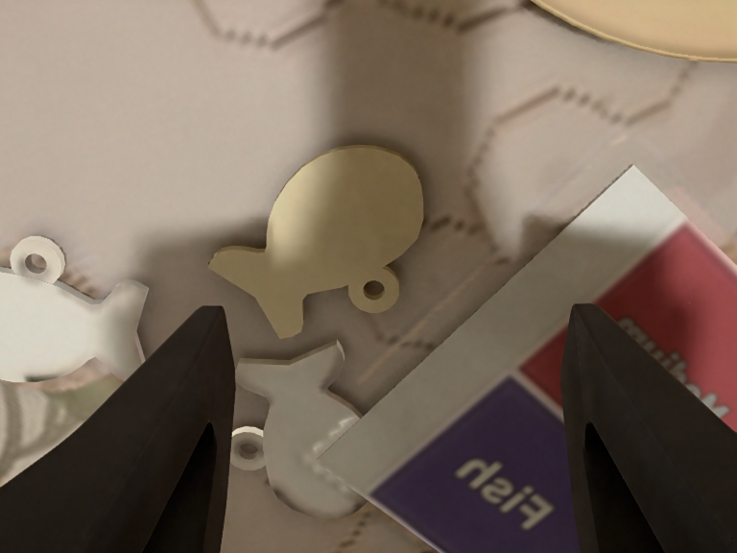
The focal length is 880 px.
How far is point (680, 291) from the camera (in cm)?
16.0
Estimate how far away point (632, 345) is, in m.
0.10
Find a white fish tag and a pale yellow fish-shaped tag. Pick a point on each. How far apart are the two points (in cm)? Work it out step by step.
White fish tag: at (307, 416), depth ≈ 17.1 cm
Pale yellow fish-shaped tag: at (360, 223), depth ≈ 15.4 cm
Gap across the image ≈ 3.8 cm
Depth gap = 17.1 - 15.4 = 1.7 cm
Straight-line distance = √(gap across the image² + depth gap²) = √(3.8² + 1.7²) = 4.2 cm
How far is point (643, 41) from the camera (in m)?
0.12
